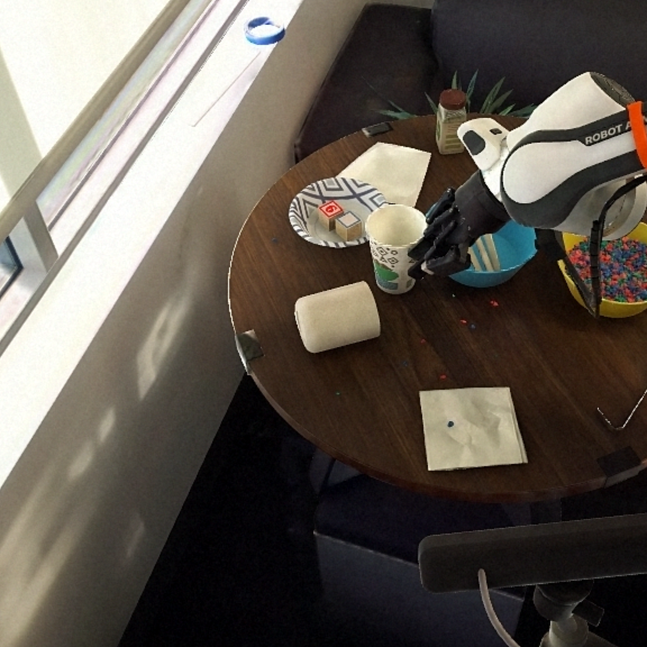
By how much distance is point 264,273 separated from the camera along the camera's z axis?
53.45 inches

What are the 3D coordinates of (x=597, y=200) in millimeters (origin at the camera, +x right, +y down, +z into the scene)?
(279, -126, 892)

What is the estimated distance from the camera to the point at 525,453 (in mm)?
1129

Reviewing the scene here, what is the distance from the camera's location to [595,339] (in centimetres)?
124.3

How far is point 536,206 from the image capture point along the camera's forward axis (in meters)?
0.877

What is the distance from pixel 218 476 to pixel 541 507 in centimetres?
112.4

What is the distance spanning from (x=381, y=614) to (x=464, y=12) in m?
1.576

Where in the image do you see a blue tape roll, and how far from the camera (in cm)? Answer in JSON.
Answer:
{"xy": [263, 19], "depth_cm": 212.4}

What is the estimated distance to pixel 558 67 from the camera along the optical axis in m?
2.390

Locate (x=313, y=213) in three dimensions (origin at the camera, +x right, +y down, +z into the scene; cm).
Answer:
(-1.5, -17.7, 142.9)

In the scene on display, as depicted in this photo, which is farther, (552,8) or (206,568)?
(552,8)

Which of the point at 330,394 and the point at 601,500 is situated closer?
the point at 330,394

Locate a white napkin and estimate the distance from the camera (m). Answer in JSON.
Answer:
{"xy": [490, 413], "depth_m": 1.164}

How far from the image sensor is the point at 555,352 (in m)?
1.233

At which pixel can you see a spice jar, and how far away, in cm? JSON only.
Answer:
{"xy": [453, 124], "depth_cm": 146.5}

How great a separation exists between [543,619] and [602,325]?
1048 millimetres

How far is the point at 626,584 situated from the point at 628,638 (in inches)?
5.01

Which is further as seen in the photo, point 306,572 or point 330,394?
point 306,572

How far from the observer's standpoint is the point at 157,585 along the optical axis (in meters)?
2.088

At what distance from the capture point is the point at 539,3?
2345 mm

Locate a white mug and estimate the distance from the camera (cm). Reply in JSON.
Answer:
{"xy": [351, 312], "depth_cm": 120.4}
